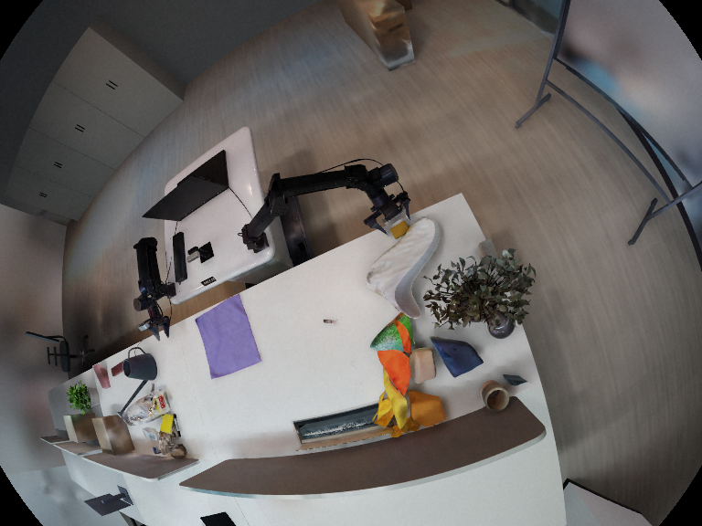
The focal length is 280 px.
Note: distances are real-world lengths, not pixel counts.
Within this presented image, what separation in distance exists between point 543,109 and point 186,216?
251.9 centimetres

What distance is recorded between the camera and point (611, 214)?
1.28 meters

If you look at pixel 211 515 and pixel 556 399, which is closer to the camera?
pixel 211 515

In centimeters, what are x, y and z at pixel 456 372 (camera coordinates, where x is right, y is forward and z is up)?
(29.7, 70.6, -30.7)

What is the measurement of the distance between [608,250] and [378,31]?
2216 mm

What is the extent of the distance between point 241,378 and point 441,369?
0.78 meters

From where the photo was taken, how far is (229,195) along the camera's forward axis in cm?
121.9

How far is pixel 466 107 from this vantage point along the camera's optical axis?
5.663ft

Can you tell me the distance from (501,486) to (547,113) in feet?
7.55

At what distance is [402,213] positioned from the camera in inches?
31.78

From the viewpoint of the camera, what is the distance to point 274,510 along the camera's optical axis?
86.5 centimetres

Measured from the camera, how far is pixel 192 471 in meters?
1.02

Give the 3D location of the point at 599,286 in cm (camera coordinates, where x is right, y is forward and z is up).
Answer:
(154.5, 125.1, -14.5)

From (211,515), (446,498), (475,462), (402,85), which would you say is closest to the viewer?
(475,462)

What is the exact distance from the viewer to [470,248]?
0.86 m

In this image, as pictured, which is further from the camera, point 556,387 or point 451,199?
point 556,387

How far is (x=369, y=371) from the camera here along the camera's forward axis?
88.4 cm
